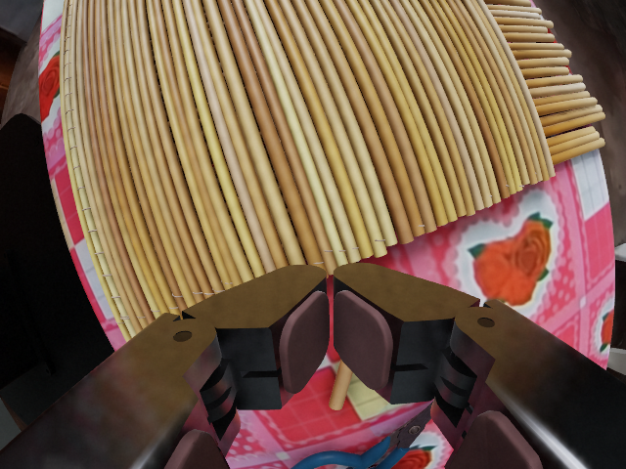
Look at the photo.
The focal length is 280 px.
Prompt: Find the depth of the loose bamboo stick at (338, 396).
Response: 16.3 centimetres.

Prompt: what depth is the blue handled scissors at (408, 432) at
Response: 16.9 centimetres.

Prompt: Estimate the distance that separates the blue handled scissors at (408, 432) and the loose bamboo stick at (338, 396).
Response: 7.1 centimetres.

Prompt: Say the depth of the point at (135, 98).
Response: 13.5 centimetres.

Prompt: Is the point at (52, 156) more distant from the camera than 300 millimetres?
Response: No.

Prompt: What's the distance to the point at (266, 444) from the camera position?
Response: 17.9 centimetres.

